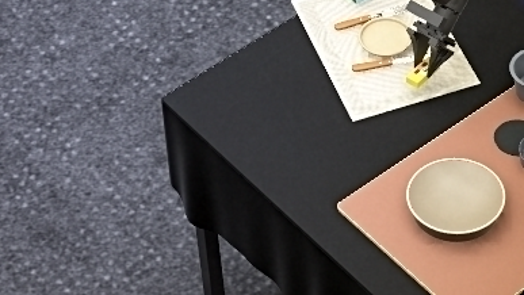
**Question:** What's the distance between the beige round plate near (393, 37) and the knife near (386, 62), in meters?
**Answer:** 0.09 meters

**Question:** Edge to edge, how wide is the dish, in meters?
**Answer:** 0.20 meters

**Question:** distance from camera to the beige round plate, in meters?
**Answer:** 4.38 meters

